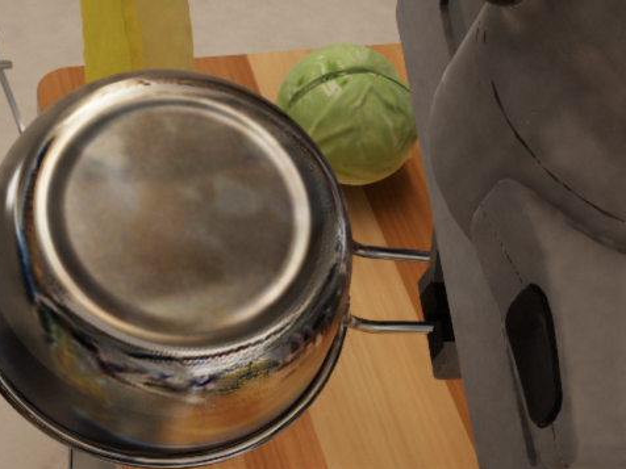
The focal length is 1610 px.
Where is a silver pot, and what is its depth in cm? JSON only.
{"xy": [209, 354], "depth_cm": 45.7}
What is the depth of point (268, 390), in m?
0.473
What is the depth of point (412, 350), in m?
0.654
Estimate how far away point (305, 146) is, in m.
0.493
